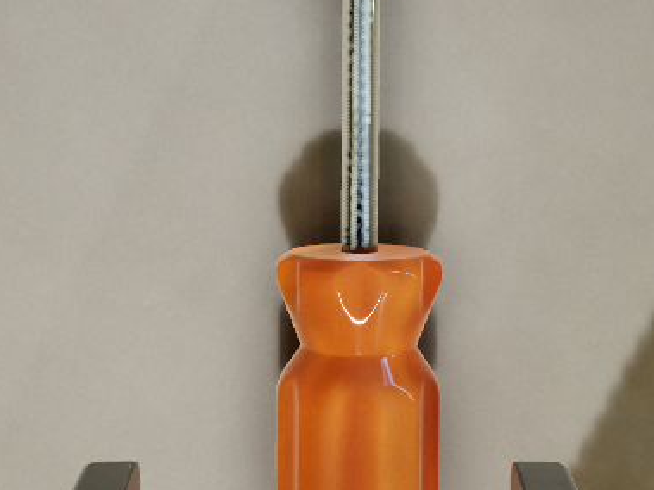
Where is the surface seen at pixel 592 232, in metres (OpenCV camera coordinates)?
(0.051, -0.002, 0.289)

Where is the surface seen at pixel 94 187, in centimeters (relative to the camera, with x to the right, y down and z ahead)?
(-4.4, -1.1, 28.8)

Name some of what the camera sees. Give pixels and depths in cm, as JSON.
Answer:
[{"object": "orange screwdriver", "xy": [366, 390], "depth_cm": 26.3}]

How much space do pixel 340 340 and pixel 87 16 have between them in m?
0.079

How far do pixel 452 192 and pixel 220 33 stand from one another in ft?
0.175

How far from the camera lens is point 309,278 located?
0.262 metres

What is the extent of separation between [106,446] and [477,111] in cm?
9.7

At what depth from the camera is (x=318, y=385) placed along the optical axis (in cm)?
26.5

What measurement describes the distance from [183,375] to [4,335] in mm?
35

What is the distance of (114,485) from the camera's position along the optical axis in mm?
170

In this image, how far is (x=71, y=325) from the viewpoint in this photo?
29.1 centimetres

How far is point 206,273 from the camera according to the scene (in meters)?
0.290

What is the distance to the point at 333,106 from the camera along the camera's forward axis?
0.286 meters

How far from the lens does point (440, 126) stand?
0.286 metres

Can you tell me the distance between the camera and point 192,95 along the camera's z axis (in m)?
0.286
